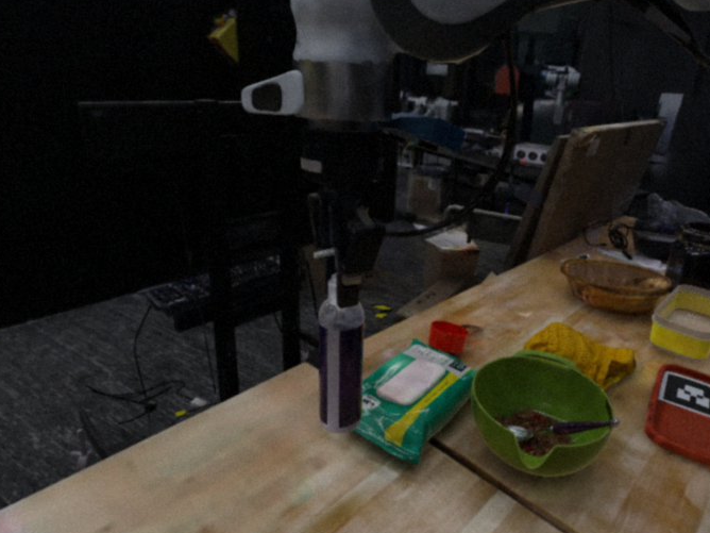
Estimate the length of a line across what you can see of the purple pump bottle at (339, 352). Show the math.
Real size ~ 4.7 cm
Edge pixels: (319, 352), (363, 352)
Size in pixels = 363 - 319 = 44 px
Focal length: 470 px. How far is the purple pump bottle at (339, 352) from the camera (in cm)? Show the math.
Distance = focal length * real size / size in pixels = 470 * 4.7 / 44 = 50.2 cm
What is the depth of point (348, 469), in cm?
60.9
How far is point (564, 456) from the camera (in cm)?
55.5
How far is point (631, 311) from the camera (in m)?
1.05
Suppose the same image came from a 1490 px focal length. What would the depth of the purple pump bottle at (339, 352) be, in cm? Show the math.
Distance = focal length * real size / size in pixels = 1490 * 4.7 / 44 = 159.2 cm
